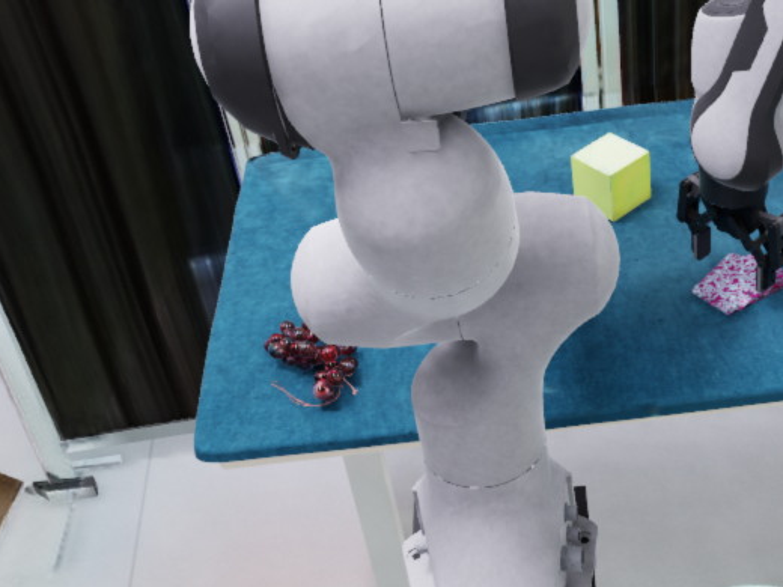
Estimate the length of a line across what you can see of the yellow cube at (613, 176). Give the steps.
Physical span ~ 9.7 cm
Endpoints: (591, 143), (634, 207)
Apparent span = sqrt((634 - 591)**2 + (207 - 143)**2) = 77 px
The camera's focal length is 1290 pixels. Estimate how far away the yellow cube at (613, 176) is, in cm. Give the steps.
Depth = focal length * physical span / apparent span = 1290 * 9.7 / 77 = 162.5 cm
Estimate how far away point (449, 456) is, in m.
1.086
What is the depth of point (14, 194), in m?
2.003
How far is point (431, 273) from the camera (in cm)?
76.3
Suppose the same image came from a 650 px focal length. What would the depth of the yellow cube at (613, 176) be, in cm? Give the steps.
Depth = focal length * physical span / apparent span = 650 * 9.7 / 77 = 81.9 cm
